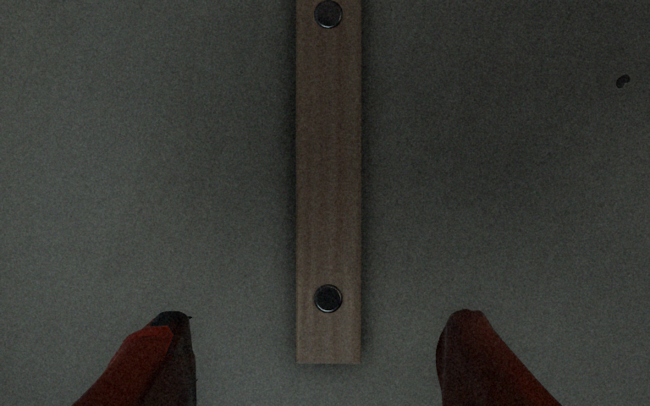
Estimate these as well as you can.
Input: Could you estimate how far the wooden stick at (337,197) is from the camera? Measure in inches.
Output: 6.7 inches
Input: the camera and point (551,185) more than 4 inches apart? Return a boolean.
Output: True
Input: Point (422,351) is how far from the camera? Measure in inches.
Output: 7.0 inches
Input: I need to know: is point (65,106) over 10 inches from the camera? Return a boolean.
Output: False
Input: Based on this photo, what's the distance between point (551,185) and the wooden stick at (337,197)? Measure in inches.
Output: 2.3 inches
Input: What's the depth of point (595,57) in this frame? Measure in inches.
Output: 7.0 inches
Input: Estimate the true distance between point (322,288) and point (422,351). Measure in inches.
Output: 1.3 inches
Input: camera to point (322,288) distance pls
Measure in inches.
Output: 6.7 inches
